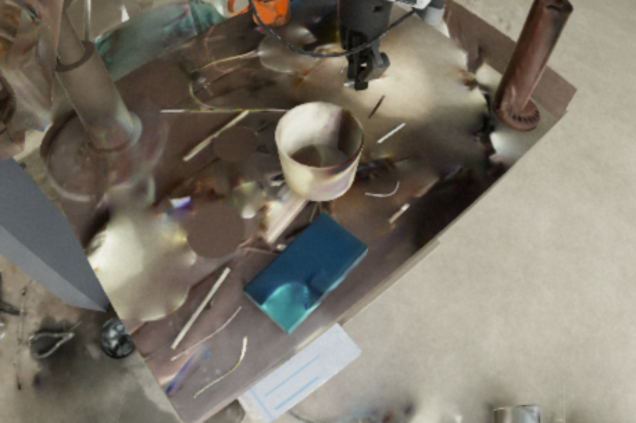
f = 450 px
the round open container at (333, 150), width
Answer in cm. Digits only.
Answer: 10
